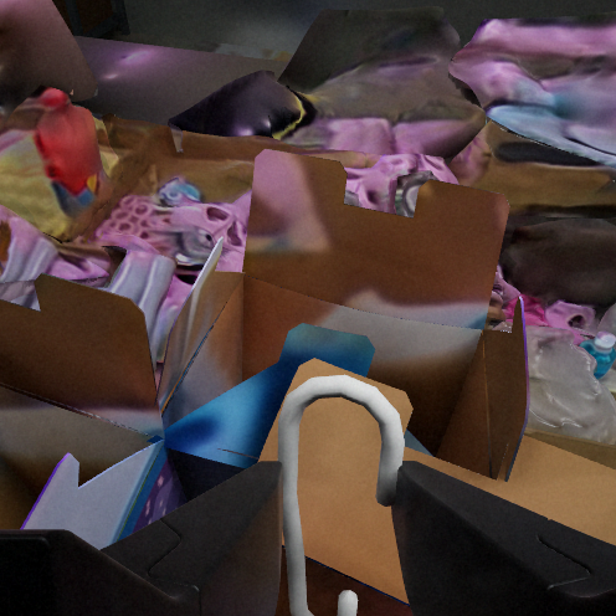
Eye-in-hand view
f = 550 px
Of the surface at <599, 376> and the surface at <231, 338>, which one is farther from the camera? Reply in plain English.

Ranking the surface at <231, 338> and the surface at <599, 376> by depth, the farther comes out as the surface at <599, 376>.

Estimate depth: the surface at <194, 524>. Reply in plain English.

The distance from the camera to the surface at <194, 524> is 6.0 centimetres.

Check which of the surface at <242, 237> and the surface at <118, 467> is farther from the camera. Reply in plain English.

Comparing how far the surface at <242, 237> and the surface at <118, 467> are from the camera, the farther is the surface at <242, 237>.

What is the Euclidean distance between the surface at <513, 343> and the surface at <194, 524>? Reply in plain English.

The straight-line distance between the surface at <513, 343> and the surface at <194, 524> is 15.0 centimetres.

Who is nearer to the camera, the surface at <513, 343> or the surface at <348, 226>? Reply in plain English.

Measured from the camera, the closer of the surface at <513, 343> and the surface at <348, 226> is the surface at <513, 343>.

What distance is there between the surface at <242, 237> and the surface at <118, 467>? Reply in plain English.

The real-world distance between the surface at <242, 237> and the surface at <118, 467> is approximately 69.3 centimetres.

